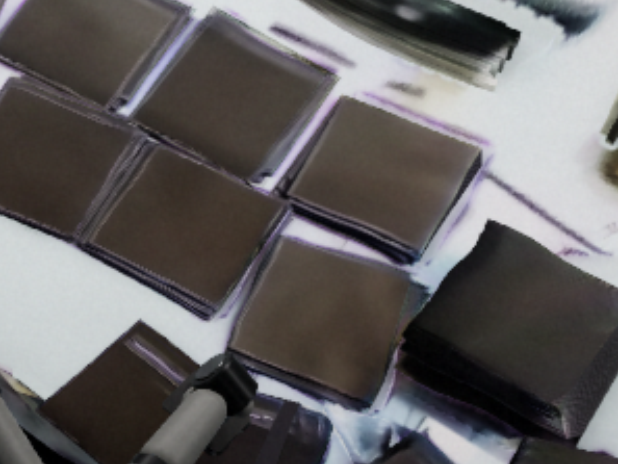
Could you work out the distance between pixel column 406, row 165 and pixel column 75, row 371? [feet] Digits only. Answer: 1.9
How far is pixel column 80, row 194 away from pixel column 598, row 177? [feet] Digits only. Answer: 2.4
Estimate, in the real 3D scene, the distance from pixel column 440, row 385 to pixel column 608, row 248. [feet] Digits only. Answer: 1.1
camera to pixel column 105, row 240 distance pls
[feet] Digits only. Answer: 12.1
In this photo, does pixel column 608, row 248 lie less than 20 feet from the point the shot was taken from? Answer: yes
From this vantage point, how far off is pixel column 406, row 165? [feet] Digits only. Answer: 12.5
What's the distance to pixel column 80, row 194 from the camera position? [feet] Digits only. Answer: 12.2
